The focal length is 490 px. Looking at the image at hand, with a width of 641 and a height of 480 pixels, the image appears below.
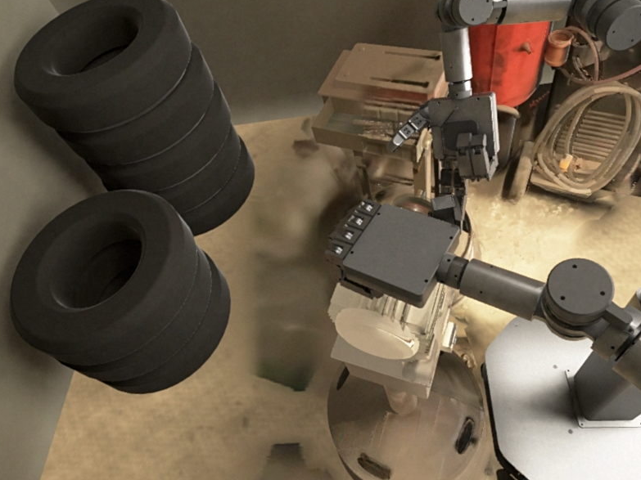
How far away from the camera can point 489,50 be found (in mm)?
1780

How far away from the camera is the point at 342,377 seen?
6.116 ft

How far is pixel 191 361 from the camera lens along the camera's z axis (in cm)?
215.2

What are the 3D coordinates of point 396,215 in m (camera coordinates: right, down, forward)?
(0.110, -0.036, 0.698)

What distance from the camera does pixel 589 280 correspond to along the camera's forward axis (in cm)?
47.1

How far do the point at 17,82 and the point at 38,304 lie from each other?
905 mm

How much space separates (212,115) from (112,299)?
0.97 m

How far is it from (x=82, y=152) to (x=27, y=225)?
0.42 m

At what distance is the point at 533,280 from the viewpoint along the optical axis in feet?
1.91

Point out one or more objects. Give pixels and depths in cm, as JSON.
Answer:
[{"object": "pink hose", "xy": [577, 80], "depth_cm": 181.9}, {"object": "brown metal box", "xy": [397, 69], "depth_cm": 143.3}]

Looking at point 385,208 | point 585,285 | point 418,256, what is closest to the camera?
point 585,285

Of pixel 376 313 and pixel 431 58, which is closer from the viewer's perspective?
pixel 376 313

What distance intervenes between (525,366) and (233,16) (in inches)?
82.90

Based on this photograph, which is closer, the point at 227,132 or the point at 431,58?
the point at 431,58

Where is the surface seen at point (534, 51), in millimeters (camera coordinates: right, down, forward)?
(805, -707, 1795)

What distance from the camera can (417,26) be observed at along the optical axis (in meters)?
2.47

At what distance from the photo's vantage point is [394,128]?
4.661 ft

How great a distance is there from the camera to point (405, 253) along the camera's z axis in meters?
0.65
